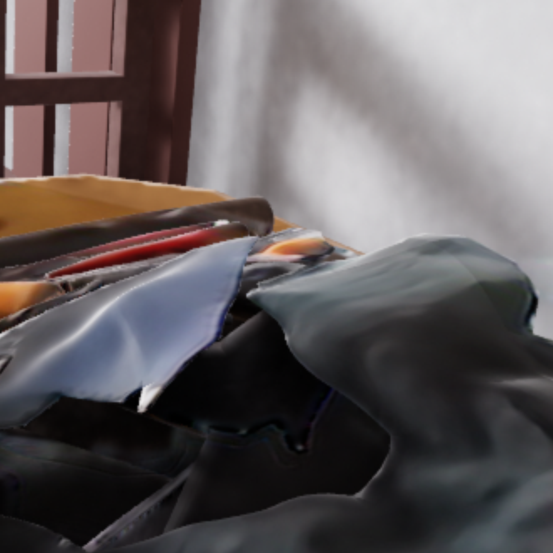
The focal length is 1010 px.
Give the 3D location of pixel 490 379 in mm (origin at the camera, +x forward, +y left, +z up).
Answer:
(394, -84, -40)

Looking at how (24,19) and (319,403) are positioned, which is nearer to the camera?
(319,403)

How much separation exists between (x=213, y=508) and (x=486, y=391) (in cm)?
11.9

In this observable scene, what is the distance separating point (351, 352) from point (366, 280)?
66 mm

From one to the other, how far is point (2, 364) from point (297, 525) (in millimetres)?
184

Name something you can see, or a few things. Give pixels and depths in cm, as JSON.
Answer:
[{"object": "grey cloth sheet", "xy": [99, 342], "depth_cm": 42.3}]

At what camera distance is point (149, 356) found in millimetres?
387

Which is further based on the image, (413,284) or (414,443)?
(413,284)

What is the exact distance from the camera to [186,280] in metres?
0.444

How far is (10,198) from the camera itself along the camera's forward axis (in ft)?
2.427

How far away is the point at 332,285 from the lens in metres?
0.439

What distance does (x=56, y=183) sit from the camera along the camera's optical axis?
781 mm

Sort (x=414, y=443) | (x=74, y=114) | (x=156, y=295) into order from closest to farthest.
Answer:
(x=414, y=443) < (x=156, y=295) < (x=74, y=114)

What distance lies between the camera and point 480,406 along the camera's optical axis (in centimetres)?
37.6

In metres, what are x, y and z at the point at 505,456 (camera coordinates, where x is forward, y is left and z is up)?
(0.372, -0.085, -0.067)

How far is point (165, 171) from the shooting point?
2.897 ft

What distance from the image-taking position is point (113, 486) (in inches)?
18.22

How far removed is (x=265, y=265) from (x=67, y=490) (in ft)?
0.710
